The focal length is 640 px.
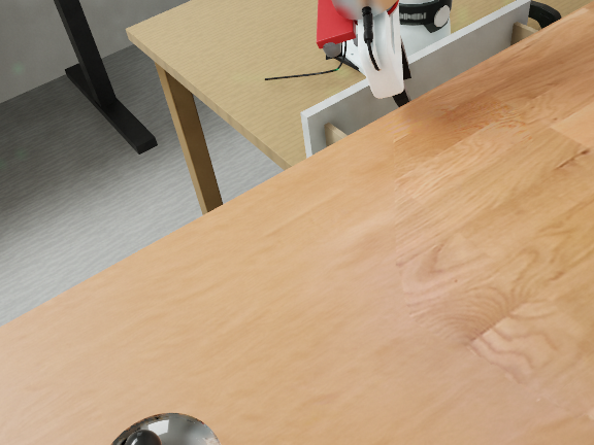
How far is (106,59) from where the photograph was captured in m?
2.517

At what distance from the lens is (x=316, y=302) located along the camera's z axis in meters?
0.612

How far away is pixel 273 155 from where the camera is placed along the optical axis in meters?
1.027

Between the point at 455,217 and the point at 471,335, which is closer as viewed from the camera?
the point at 471,335

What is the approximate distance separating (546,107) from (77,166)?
1629 mm

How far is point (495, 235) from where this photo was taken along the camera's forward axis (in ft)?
2.114

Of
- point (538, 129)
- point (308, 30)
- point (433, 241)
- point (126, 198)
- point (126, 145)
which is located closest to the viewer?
point (433, 241)

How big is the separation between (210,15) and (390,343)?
100.3 centimetres

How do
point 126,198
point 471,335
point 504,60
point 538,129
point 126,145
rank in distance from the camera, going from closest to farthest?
1. point 471,335
2. point 538,129
3. point 504,60
4. point 126,198
5. point 126,145

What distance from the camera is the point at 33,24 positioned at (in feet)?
7.546

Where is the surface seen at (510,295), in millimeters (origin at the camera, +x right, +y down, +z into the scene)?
(197, 67, 592)

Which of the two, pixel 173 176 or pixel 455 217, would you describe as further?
pixel 173 176

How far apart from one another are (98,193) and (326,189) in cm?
138.6

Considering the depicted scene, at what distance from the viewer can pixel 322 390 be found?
54.6cm

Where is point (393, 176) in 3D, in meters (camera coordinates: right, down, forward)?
(0.109, -0.052, 0.722)

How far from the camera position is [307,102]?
1102 millimetres

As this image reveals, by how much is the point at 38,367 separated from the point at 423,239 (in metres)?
0.393

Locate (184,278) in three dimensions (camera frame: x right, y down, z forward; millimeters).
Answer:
(-116, 58, 653)

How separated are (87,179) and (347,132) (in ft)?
4.223

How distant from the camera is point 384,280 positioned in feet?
2.036

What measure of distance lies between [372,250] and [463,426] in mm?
201

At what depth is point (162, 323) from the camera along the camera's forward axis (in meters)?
0.615

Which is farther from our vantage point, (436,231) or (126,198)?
(126,198)
